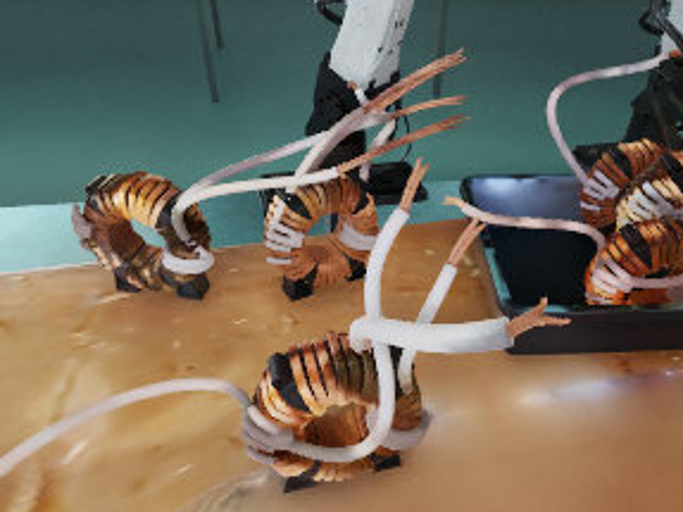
Measured from the camera, the point at x=548, y=170 is 2.530 metres away.
Measured from the camera, the toroid near x=113, y=203 is 0.503 metres away.
Measured from the camera, the point at x=539, y=346 is 0.467 metres away.
Measured from the camera, the point at x=465, y=267 is 0.594 metres away.
Measured from the camera, the point at x=631, y=339 is 0.462 metres away.
Measured from the camera, the point at x=217, y=396 is 0.449 metres away.
The point at x=624, y=265 has a depth from the camera of 0.427 metres.
